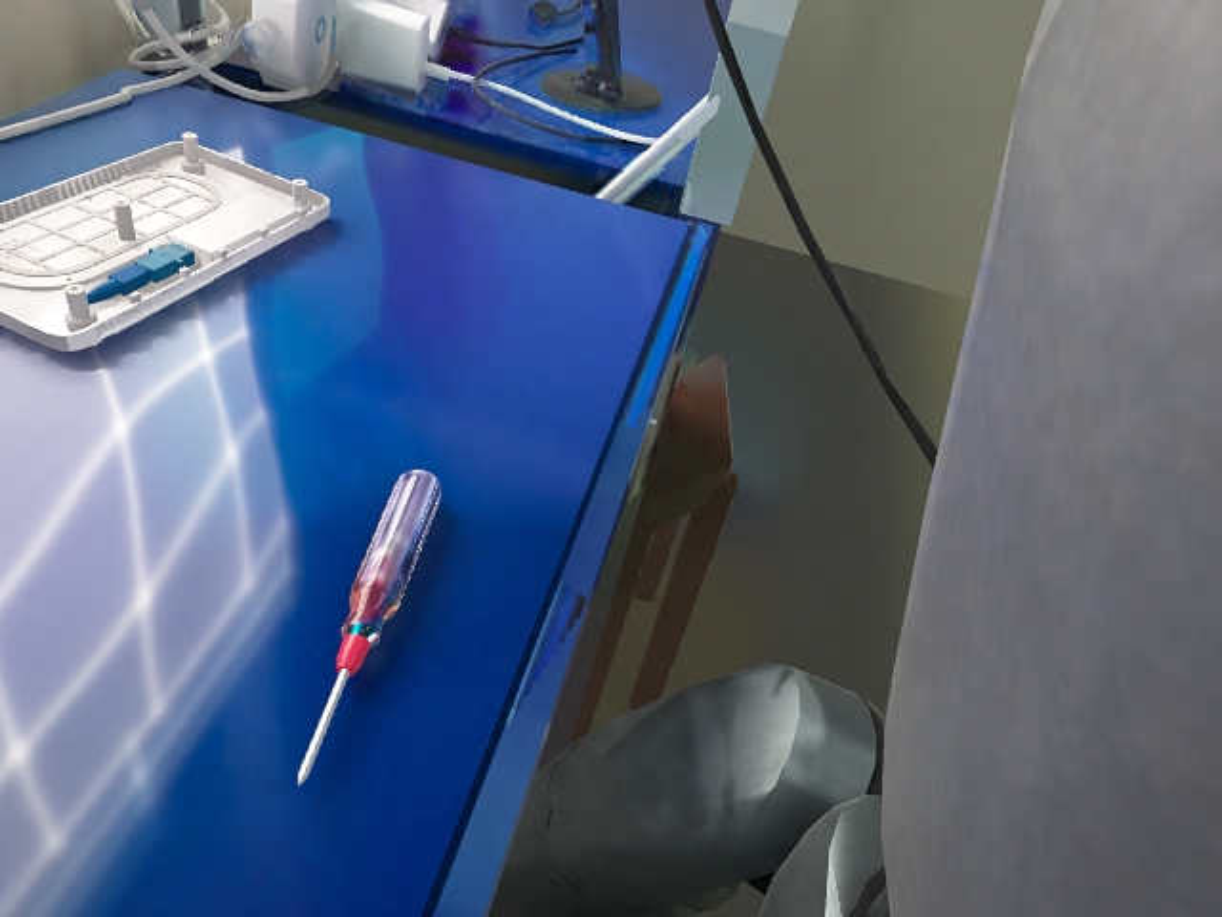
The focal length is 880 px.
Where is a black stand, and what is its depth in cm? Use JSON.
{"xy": [606, 90], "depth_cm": 68.7}
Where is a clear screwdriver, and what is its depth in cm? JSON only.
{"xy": [398, 535], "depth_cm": 30.2}
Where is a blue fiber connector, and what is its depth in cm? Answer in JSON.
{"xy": [117, 285], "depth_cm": 38.7}
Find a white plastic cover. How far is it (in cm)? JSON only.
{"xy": [146, 222], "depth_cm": 43.5}
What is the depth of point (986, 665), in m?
0.14
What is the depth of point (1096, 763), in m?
0.10
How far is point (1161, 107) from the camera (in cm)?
8.7
